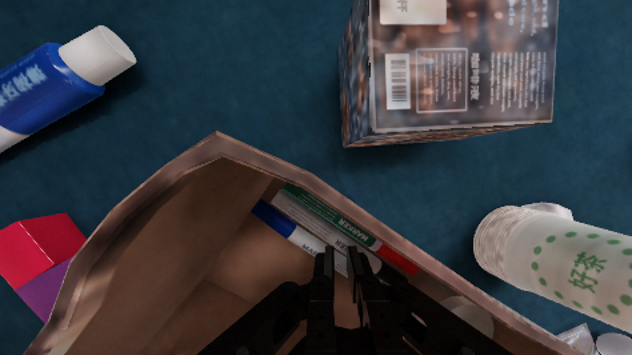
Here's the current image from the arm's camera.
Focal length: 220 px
1. gap between jaw tips and the white marker at pixel x=296, y=236?
[1] 0.176 metres
[2] 0.359 metres
[3] 0.087 metres
[4] 0.043 metres
[4] 0.043 metres
2. Align with the point at x=154, y=3: left or right?
[1] left
[2] right
[1] left
3. Looking at this frame, should the TCP go left to align with the point at x=236, y=3?
[1] No
[2] Yes
[2] Yes
4. To point my fingers straight at the point at x=236, y=3, up or down in my image?
[1] up
[2] down
[1] up
5. How far must I push the gripper forward so the fingertips line up with the point at x=154, y=3?
[1] 0.062 metres
[2] 0.135 metres
[3] 0.296 metres
[4] 0.028 metres
[1] 0.062 metres
6. From the gripper's perspective, how far above or below its aim is the point at x=154, y=3?
[1] 0.186 metres down
[2] 0.186 metres up
[2] 0.186 metres up
